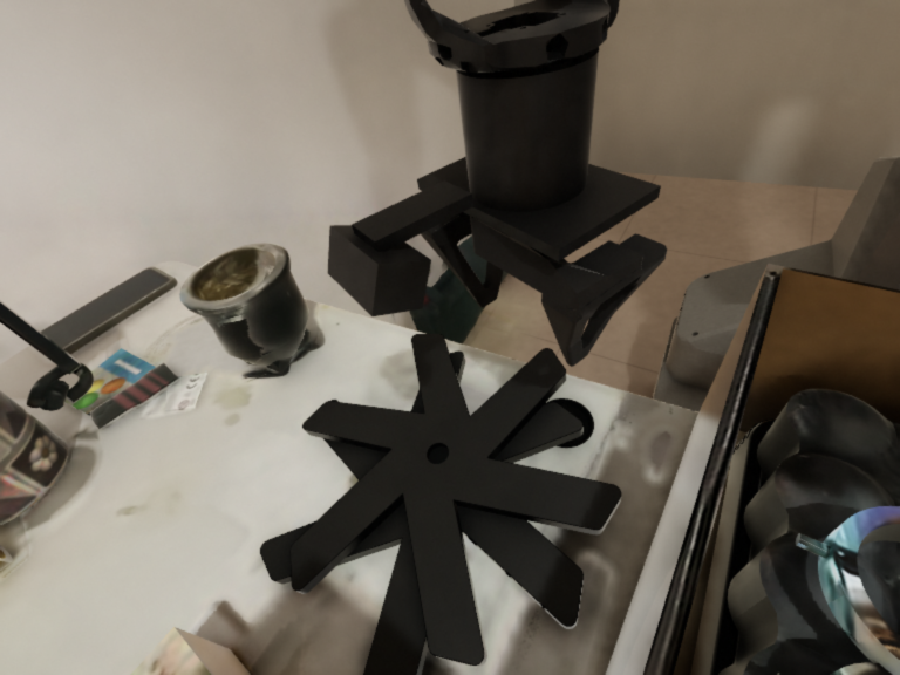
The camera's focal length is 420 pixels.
gripper opening for the black mate gourd cup at pixel (231, 287) = 117 millimeters
true distance the dark grey rectangular bar at pixel (116, 306) to the black mate gourd cup at pixel (231, 287) = 297 millimeters
depth to the small white rectangle at pixel (190, 389) = 439 millimeters
